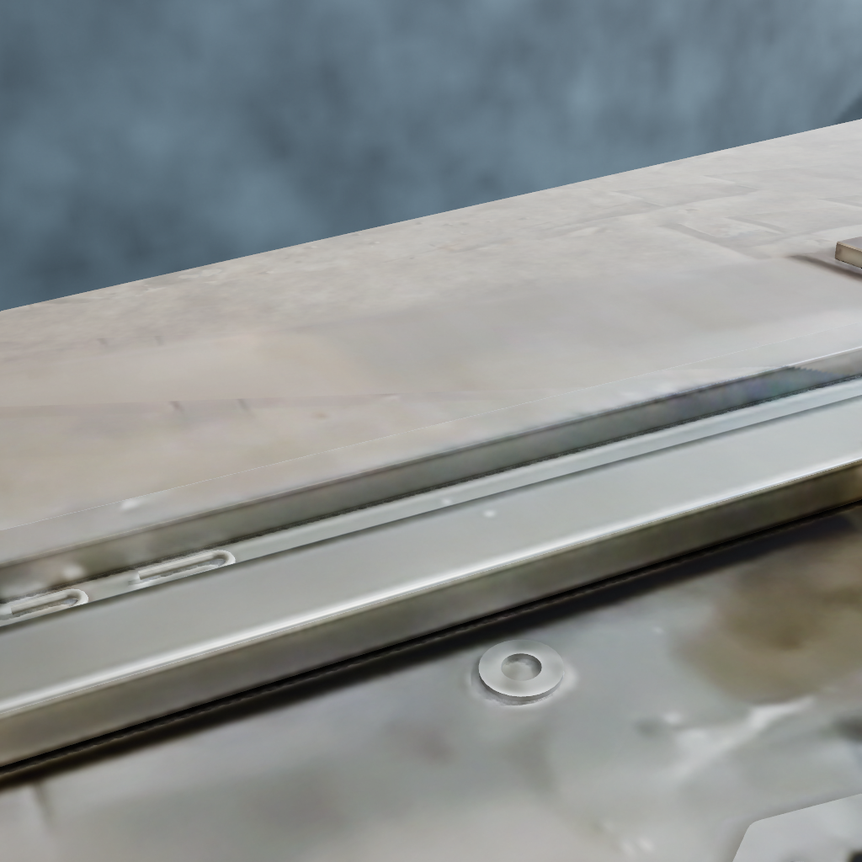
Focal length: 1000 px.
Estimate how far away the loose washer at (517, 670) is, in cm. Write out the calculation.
Actual size ≈ 2.7 cm
Opposite edges: (479, 670), (563, 670)
Size in the image = 563 − 479 = 84 px
Distance = focal length × actual size / size in the image = 1000 × 2.7 / 84 = 32.1 cm
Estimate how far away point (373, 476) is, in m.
0.41
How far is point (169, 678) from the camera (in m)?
0.30
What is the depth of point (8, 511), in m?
0.43
